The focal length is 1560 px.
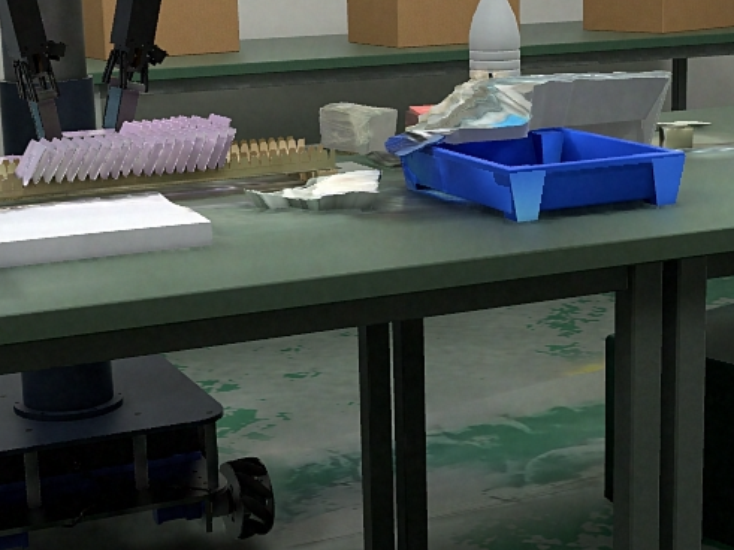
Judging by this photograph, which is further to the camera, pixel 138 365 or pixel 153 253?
pixel 138 365

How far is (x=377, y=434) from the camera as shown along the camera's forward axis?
2483mm

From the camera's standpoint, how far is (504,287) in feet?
5.48

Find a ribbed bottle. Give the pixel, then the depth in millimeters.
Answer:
[492,26], 2414 millimeters

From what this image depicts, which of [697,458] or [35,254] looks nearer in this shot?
[35,254]

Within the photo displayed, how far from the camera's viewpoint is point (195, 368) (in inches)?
156.19

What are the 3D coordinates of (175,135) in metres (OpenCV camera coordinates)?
(-0.241, -0.176, 1.964)

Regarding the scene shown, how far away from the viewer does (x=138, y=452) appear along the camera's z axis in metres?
2.68

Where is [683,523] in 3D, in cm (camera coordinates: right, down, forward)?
(36.9, 29.0, 181.7)

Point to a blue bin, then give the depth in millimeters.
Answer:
[577,168], 1791 millimeters

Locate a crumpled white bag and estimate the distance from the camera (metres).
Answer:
(323, 192), 1.881 metres

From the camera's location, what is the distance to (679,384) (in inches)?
69.94

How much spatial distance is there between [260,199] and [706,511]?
4.119ft

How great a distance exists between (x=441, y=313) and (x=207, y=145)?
0.50 m

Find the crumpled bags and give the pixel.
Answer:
(546, 96)

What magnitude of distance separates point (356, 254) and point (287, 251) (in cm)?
7.7

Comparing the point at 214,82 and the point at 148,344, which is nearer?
the point at 148,344

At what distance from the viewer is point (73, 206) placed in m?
1.88

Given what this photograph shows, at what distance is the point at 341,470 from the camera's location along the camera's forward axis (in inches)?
125.79

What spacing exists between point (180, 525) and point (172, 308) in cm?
152.5

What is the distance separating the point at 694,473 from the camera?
180.9 centimetres
